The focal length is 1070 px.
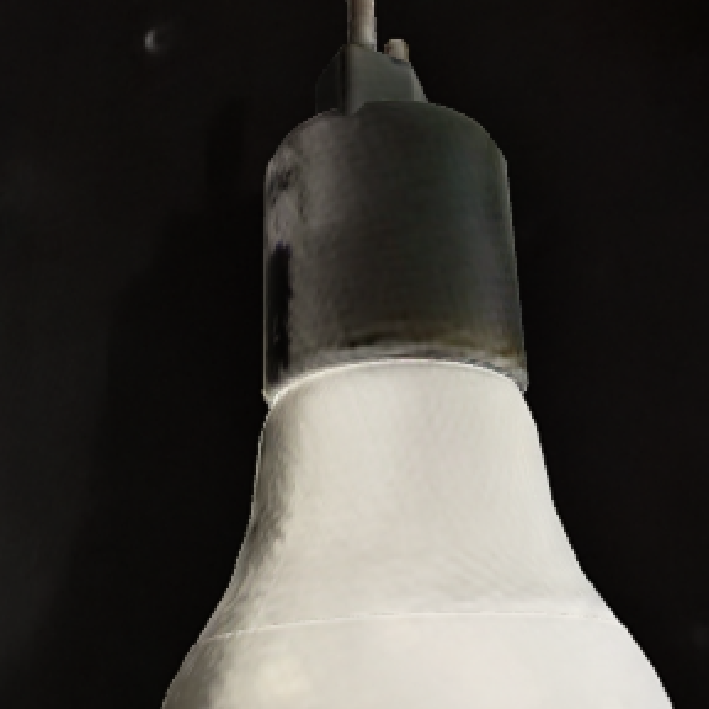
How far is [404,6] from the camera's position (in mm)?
173

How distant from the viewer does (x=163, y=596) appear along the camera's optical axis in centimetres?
17.2

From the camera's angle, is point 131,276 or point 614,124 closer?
point 614,124

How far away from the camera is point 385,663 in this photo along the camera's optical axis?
0.102 m

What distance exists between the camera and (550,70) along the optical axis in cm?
16.0

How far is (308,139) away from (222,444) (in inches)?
2.25

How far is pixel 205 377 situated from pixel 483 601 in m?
0.081

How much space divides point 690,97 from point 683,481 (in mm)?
54

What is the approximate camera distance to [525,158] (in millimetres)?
159

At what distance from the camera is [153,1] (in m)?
0.196

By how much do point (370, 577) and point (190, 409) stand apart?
0.243ft

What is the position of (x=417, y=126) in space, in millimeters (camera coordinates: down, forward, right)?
(-29, 134, 8)

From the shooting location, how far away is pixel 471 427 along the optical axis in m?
0.121

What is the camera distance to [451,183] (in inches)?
5.22

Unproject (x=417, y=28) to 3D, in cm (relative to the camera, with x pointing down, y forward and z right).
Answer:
(-5.3, 17.1, 1.0)
